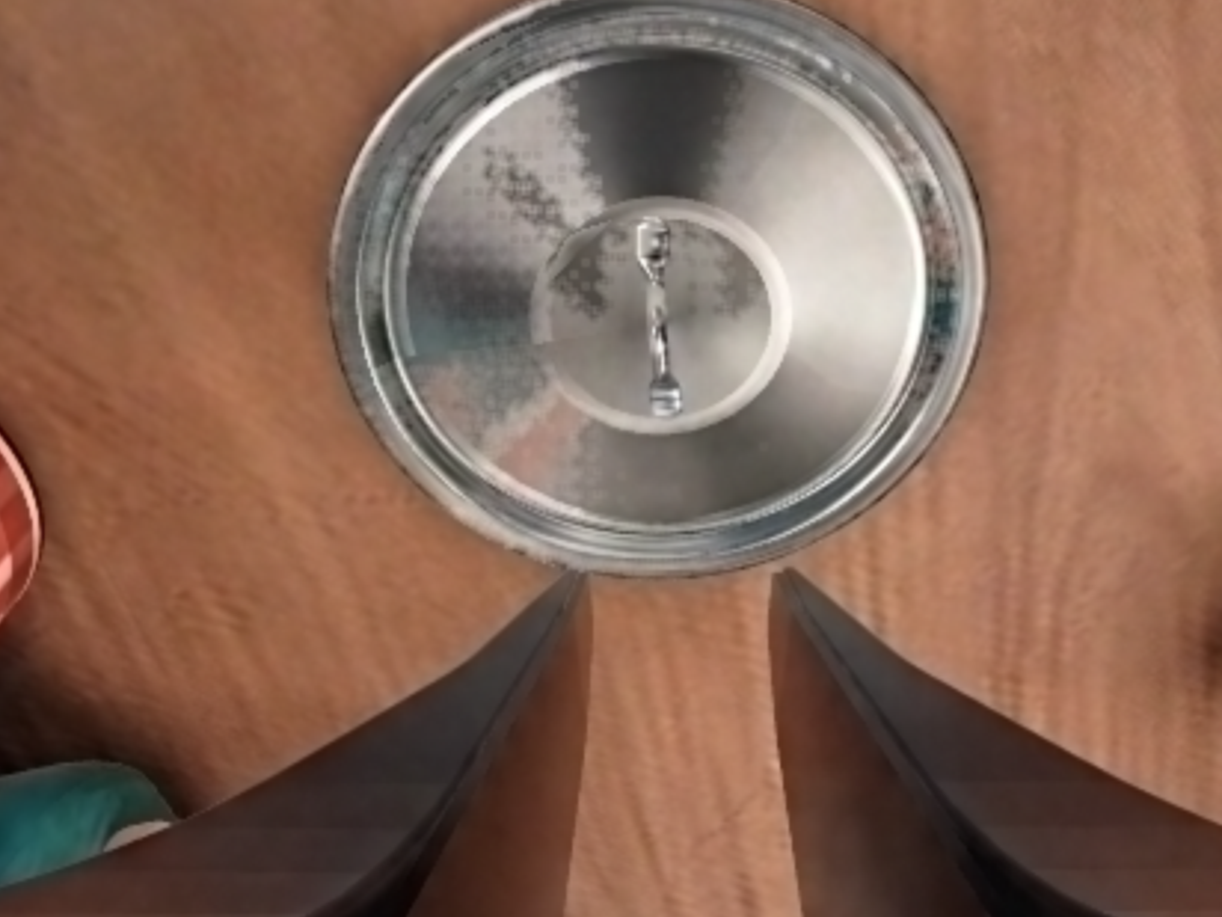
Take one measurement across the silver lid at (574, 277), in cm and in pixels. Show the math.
True size ≈ 9.9 cm
Edges: (326, 277), (989, 277)
Size in the image = 989 - 326 = 663 px
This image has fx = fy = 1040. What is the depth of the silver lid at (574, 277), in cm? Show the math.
Depth = focal length × true size / size in the image = 1040 × 9.9 / 663 = 15.5 cm
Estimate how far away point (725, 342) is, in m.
0.16
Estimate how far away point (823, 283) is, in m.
0.16
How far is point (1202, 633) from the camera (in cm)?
19.3
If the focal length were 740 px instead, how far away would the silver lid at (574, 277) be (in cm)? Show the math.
Depth = focal length × true size / size in the image = 740 × 9.9 / 663 = 11.0 cm
